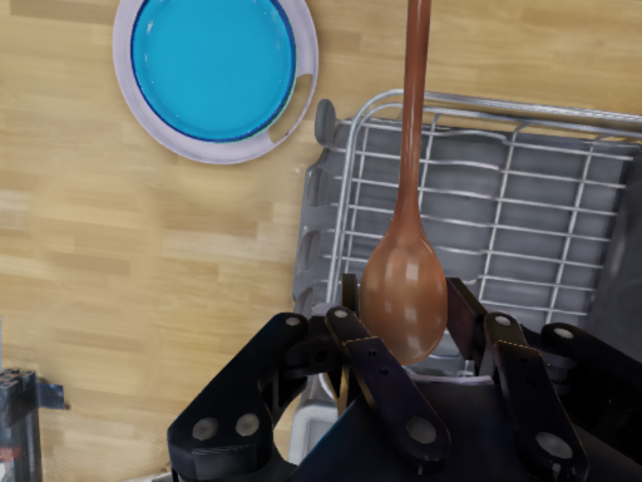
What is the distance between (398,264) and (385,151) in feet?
0.85

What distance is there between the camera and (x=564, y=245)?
37.7 cm

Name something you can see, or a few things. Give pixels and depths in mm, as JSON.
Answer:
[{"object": "bright blue plate", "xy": [230, 47], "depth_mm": 371}, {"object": "brown spoon", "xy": [405, 315], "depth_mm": 162}]

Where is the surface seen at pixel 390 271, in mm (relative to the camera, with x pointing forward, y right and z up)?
(165, 35, -16)

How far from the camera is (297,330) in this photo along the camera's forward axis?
0.362ft

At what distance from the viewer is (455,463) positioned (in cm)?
6.7

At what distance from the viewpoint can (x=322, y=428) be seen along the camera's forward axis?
478 mm

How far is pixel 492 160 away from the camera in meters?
0.38

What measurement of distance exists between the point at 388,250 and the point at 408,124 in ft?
0.21

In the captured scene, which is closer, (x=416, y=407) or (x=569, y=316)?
(x=416, y=407)

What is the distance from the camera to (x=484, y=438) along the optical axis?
0.07 m

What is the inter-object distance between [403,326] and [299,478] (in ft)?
0.34

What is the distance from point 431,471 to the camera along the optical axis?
6.4 centimetres

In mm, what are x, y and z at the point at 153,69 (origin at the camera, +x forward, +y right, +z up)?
(373, -192, 196)

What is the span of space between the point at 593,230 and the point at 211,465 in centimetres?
46.4

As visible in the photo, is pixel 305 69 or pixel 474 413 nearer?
pixel 474 413

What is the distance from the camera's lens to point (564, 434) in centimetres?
6.8
